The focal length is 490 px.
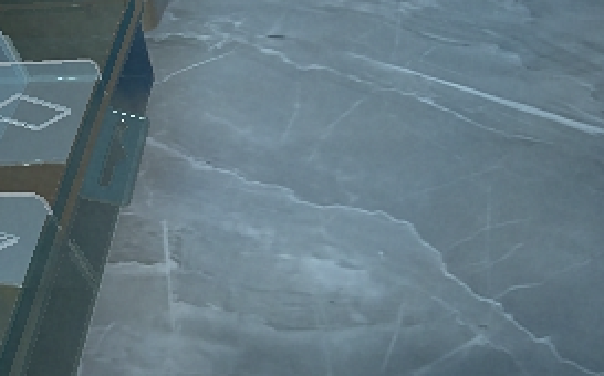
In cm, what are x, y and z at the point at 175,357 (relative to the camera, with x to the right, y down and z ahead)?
(-4.6, 6.1, 16.3)

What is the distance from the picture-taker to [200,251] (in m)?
0.191

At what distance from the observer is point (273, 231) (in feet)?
0.651

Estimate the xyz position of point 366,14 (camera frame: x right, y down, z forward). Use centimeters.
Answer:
(3.2, -9.9, 29.9)

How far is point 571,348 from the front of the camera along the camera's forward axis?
0.562 ft

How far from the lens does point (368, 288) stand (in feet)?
0.600

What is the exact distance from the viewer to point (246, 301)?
0.178m

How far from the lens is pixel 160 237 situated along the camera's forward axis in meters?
0.195

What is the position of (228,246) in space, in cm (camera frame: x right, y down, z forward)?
(-3.2, 2.5, 19.3)

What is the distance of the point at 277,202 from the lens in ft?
0.683

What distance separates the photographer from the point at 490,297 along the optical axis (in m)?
0.182

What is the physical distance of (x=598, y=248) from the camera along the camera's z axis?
7.76 inches
